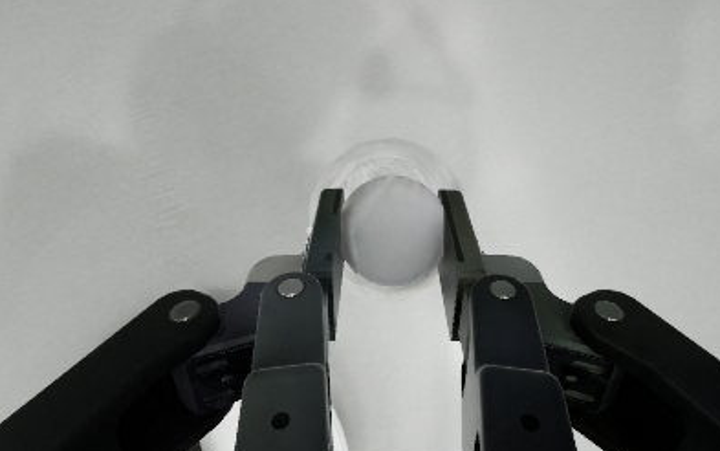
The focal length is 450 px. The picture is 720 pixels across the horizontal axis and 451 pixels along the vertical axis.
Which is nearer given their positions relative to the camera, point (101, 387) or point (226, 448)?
point (101, 387)

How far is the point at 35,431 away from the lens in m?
0.069

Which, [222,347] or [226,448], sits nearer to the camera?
[222,347]

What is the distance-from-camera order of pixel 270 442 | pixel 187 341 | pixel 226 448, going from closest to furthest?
pixel 270 442 → pixel 187 341 → pixel 226 448

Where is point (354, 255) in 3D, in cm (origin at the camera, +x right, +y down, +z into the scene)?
(-0.1, 0.7, 12.0)

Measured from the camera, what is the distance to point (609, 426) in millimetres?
91

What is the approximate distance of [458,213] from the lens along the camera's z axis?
0.380 ft

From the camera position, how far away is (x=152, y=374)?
0.079 meters

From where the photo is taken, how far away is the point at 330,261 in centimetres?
10.1

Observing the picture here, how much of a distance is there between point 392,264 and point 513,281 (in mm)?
36

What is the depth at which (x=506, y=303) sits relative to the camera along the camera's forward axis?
0.086 m

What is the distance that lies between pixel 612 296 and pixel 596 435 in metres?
0.026

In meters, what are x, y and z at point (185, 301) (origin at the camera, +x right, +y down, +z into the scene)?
(-0.032, 0.013, 0.089)

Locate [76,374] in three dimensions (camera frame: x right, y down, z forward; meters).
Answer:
(-0.044, 0.023, 0.077)

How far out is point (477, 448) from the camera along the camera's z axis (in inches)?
2.87

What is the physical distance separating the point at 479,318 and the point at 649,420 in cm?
3.9

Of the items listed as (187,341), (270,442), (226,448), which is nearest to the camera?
(270,442)

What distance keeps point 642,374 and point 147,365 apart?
8.1 cm

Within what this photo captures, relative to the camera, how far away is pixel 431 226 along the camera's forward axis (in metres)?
0.118

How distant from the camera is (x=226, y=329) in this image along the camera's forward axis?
90 mm

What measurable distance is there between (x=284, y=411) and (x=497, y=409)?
29 millimetres

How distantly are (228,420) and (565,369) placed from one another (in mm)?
329

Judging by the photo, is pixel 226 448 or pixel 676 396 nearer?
pixel 676 396
